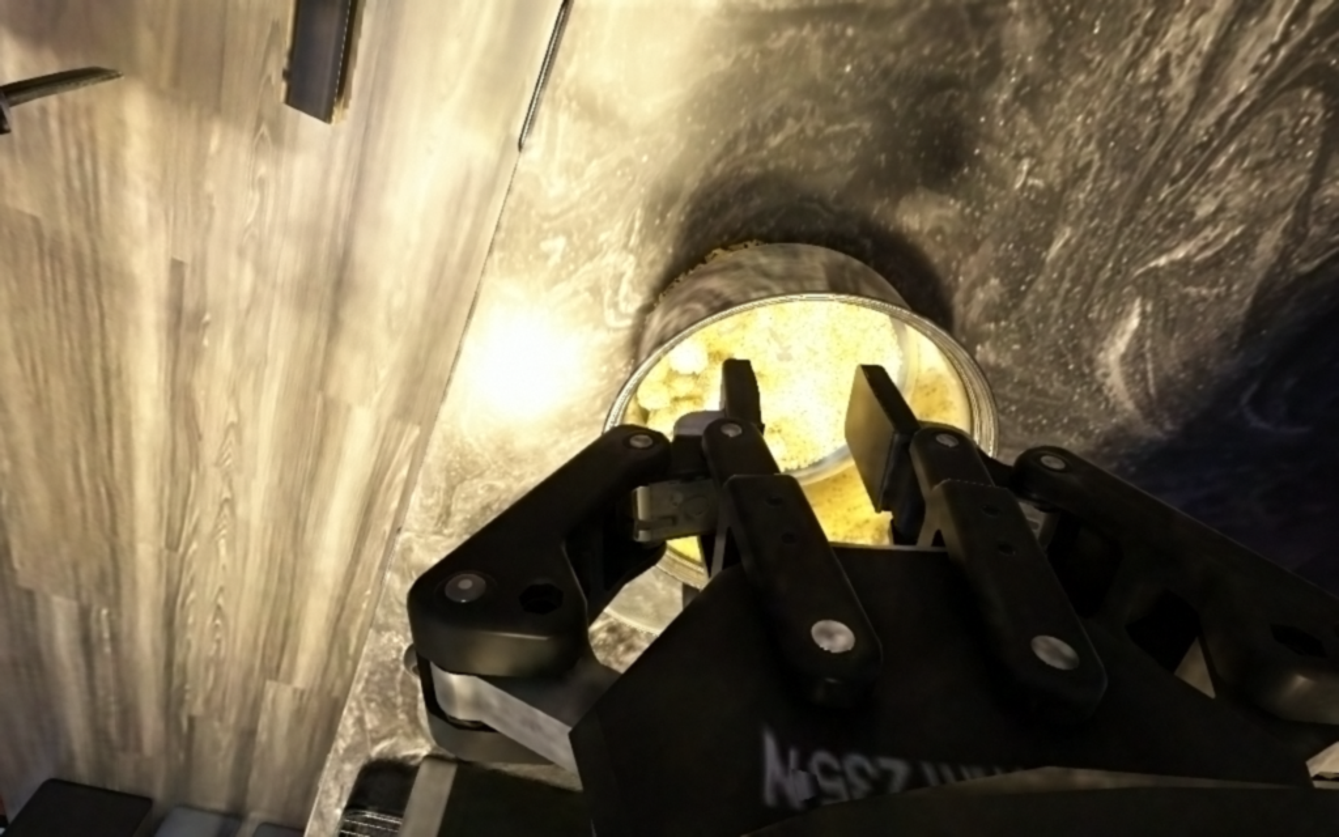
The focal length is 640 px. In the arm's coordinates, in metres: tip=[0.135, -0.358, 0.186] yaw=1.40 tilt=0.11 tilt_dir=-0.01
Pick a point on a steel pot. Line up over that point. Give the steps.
Steel pot: pixel (796, 276)
Spot straight below the gripper: (745, 203)
Error right in the picture ≈ 0.018 m
Error up in the picture ≈ -0.010 m
Picture right, in the arm's axes = (cos(yaw), sin(yaw)) = (cos(1.40), sin(1.40)) = (0.170, 0.985)
Picture up, in the arm's axes = (-sin(yaw), cos(yaw)) = (-0.985, 0.170)
Move = error right × picture right + error up × picture up = 0.018 × (0.170, 0.985) + (-0.010) × (-0.985, 0.170) = (0.013, 0.016) m
Goal = tip + move = (0.135, -0.358) + (0.013, 0.016) = (0.148, -0.342) m
Distance to move = √(0.013² + 0.016²) = 0.021 m
Lined up before moving (within 0.02 m)? 0.021 ≥ 0.02, so no
